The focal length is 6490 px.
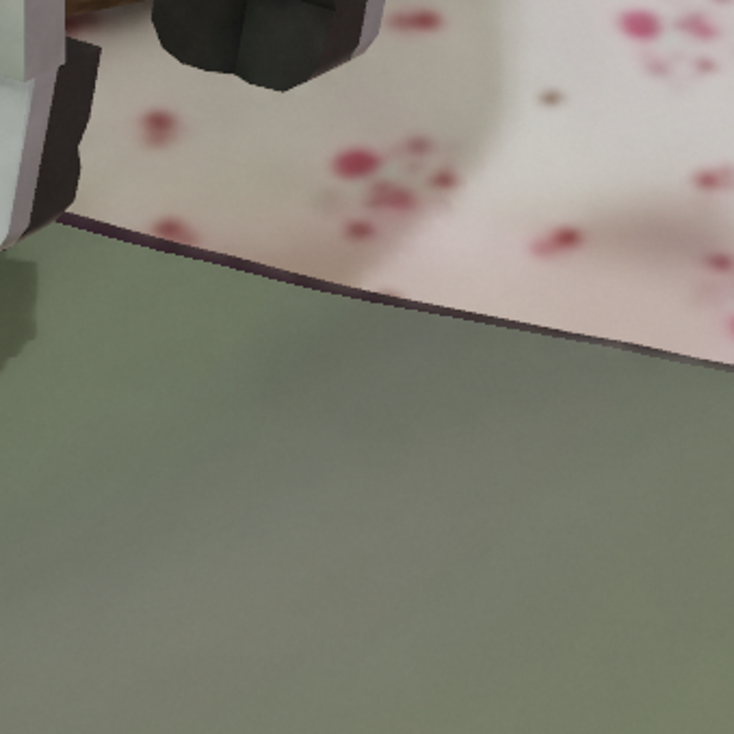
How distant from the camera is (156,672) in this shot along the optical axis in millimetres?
541

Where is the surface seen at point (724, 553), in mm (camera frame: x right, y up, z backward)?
(30, -16, -548)

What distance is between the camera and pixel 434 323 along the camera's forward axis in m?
0.572

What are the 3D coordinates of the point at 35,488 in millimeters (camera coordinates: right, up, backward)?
(-29, -10, -560)

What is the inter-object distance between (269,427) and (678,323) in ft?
0.624

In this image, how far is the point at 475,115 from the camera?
0.776m

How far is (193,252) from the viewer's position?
58.5cm

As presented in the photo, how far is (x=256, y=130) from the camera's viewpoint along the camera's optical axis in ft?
2.538

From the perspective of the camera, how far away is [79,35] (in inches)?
30.98

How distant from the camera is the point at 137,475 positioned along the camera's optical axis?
56.0cm

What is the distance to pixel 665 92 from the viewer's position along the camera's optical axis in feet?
2.557

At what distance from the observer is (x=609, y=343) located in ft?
1.867

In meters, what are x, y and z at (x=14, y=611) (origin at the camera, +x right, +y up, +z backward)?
(-0.030, -0.021, -0.547)

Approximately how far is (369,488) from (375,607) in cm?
1.5
